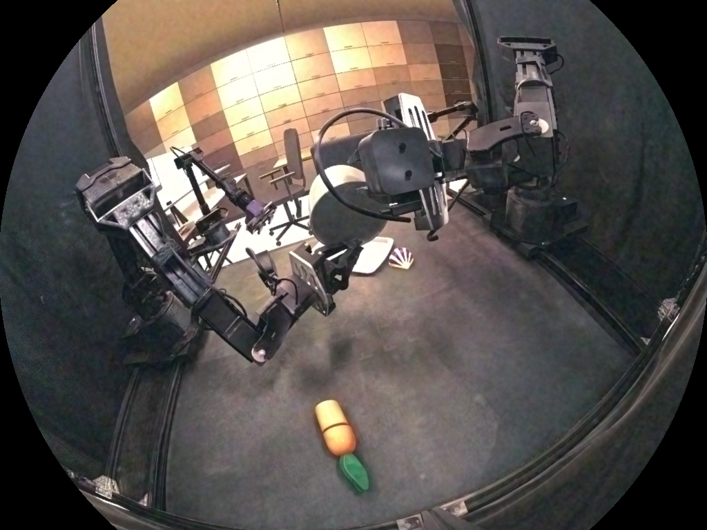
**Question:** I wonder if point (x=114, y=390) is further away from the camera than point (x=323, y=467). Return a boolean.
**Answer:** true

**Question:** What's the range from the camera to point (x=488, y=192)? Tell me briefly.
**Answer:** Roughly 0.201 metres.

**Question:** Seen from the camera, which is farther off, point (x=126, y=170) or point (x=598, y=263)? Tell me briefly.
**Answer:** point (x=598, y=263)

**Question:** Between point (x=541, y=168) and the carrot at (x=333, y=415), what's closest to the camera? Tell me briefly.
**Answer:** Point (x=541, y=168) is the nearer one.

